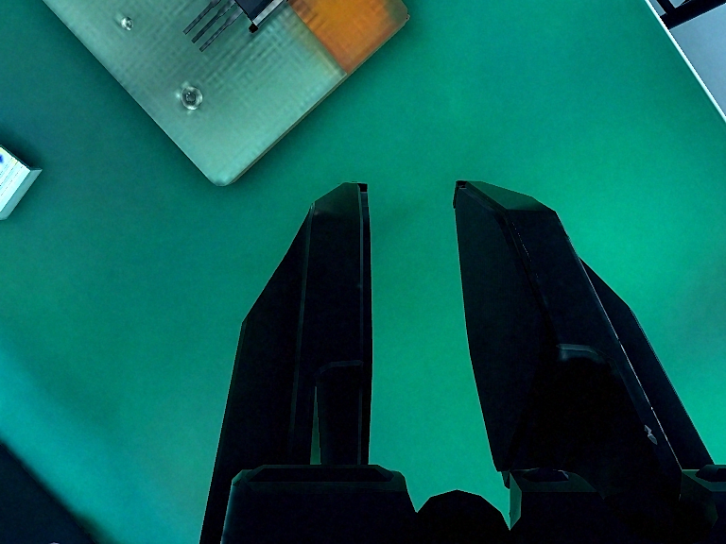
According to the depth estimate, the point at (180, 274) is 14.9cm from the camera.
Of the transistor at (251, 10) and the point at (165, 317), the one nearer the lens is the transistor at (251, 10).
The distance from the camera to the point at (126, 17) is 12.8cm.
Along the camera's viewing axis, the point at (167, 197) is 14.5cm out.
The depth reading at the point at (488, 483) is 16.4cm.
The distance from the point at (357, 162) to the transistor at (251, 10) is 4.3cm.
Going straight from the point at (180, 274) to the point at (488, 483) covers 10.6cm.
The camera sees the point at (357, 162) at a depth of 14.4cm.
